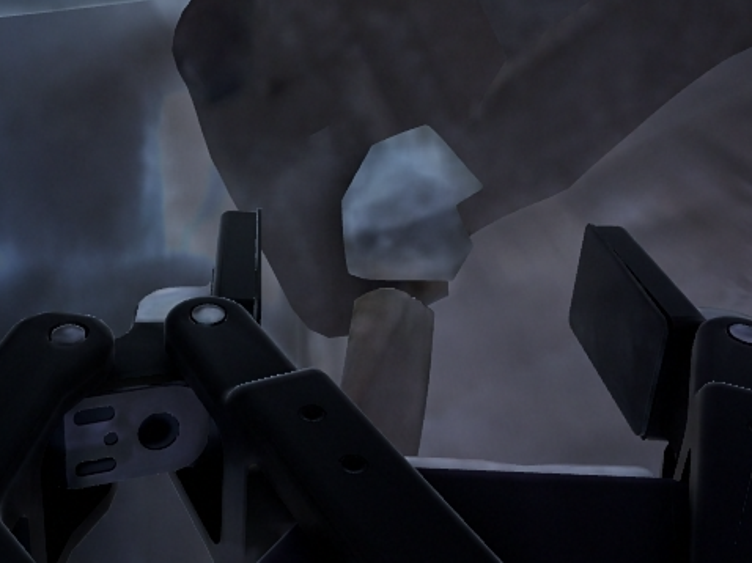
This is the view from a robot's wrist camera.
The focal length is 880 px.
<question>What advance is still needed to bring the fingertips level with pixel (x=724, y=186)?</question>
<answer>16.2 cm</answer>
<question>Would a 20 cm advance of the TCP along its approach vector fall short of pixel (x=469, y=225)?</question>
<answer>nope</answer>
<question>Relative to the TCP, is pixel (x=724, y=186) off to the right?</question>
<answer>yep</answer>
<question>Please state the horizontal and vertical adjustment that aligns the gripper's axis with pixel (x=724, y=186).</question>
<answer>right by 14.7 cm and down by 5.1 cm</answer>
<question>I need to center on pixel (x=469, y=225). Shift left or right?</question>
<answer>right</answer>
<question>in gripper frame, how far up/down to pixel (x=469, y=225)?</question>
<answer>down by 6.7 cm</answer>
